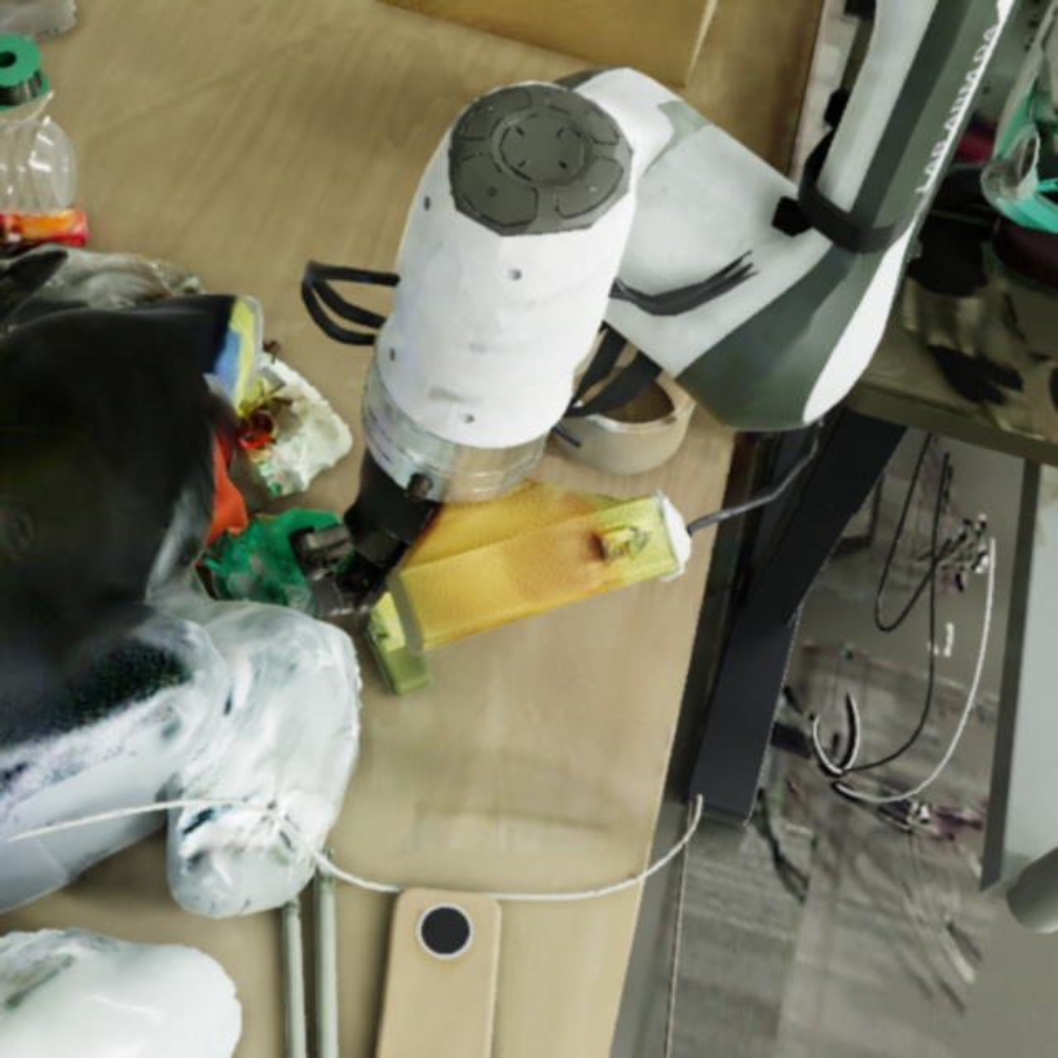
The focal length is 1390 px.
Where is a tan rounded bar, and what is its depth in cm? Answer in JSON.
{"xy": [443, 1009], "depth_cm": 69.7}
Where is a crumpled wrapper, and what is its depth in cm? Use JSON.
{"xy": [283, 425], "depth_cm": 82.8}
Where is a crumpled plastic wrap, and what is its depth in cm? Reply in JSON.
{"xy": [283, 655], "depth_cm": 69.6}
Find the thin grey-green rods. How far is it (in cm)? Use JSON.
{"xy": [326, 1022], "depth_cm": 69.1}
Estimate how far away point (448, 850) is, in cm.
74.7
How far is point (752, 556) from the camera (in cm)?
166.7
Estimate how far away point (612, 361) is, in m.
0.649
